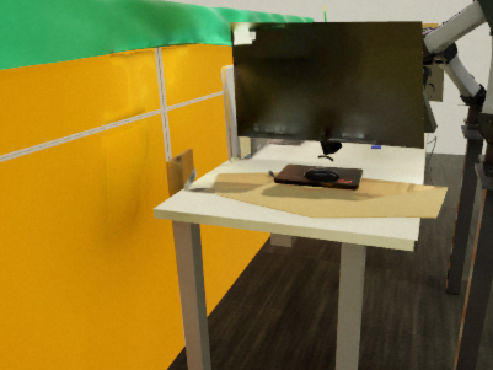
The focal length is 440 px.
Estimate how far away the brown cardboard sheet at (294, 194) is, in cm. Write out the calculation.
True span ≈ 56.6 cm
Opposite edges: (215, 190), (442, 203)
Span in the image = √((442 − 215)² + (203 − 190)²) = 227 px
Distance from the camera = focal length × true span / span in the image = 440 × 56.6 / 227 = 109.7 cm
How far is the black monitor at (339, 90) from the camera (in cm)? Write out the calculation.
True span ≈ 49.6 cm
Opposite edges: (235, 92), (425, 90)
Span in the image = √((425 − 235)² + (92 − 90)²) = 190 px
Distance from the camera = focal length × true span / span in the image = 440 × 49.6 / 190 = 114.9 cm
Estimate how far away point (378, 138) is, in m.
1.137
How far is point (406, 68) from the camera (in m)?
1.070
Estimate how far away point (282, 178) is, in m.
1.217
